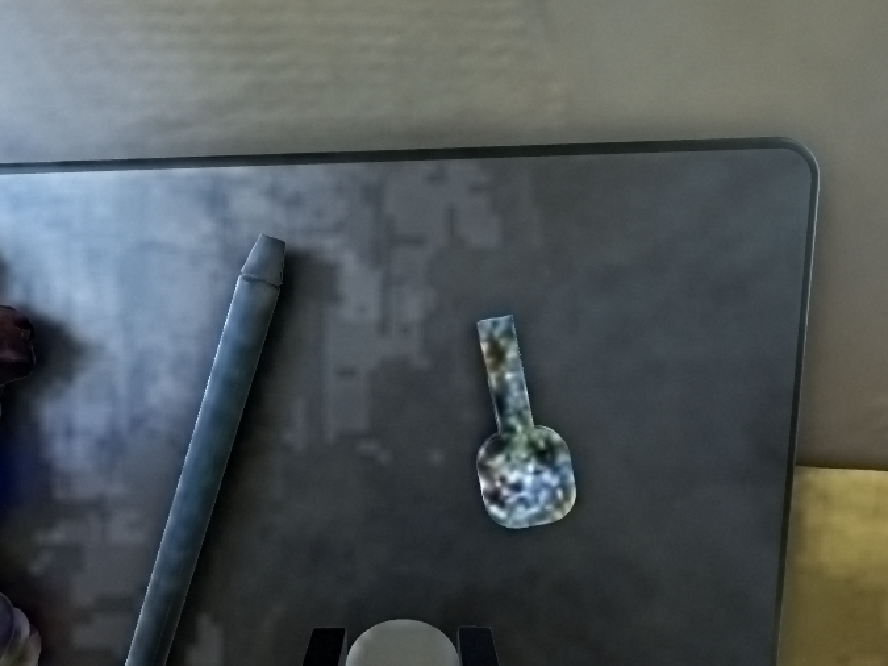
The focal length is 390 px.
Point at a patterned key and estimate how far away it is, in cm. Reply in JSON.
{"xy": [518, 499], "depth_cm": 9.7}
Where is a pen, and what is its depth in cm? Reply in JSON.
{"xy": [211, 461], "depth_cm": 9.2}
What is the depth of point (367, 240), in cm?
9.4
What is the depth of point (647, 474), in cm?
9.9
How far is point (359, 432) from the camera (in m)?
0.099
